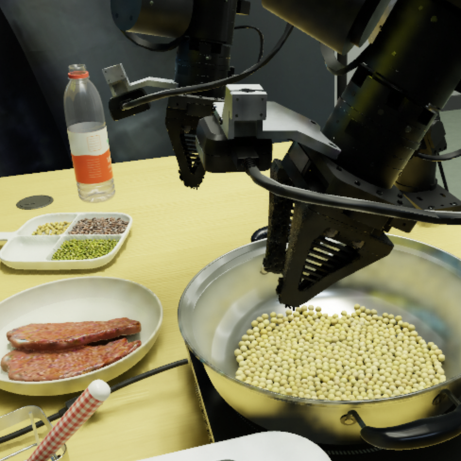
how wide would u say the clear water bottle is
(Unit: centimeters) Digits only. 6.1
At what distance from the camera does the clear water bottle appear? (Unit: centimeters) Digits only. 109.9
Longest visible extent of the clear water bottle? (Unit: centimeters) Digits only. 22.4
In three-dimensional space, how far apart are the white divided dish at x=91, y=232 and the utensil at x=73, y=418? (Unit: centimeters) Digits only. 57.5
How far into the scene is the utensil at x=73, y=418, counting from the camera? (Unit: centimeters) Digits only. 45.0
